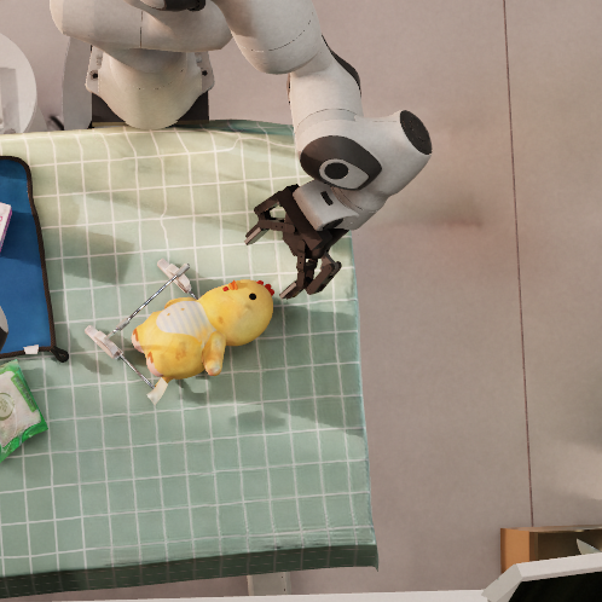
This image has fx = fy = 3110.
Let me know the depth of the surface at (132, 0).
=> Around 4.09 m.
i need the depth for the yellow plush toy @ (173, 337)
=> Depth: 4.37 m.
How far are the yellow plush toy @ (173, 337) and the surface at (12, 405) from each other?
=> roughly 0.25 m
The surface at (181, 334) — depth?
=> Approximately 4.37 m.
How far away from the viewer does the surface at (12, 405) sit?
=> 4.42 m from the camera.
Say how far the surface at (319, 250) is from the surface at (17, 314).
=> My estimate is 0.48 m.
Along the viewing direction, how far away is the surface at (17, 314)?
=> Its depth is about 4.47 m.
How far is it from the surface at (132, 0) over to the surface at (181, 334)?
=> The distance is about 0.53 m.
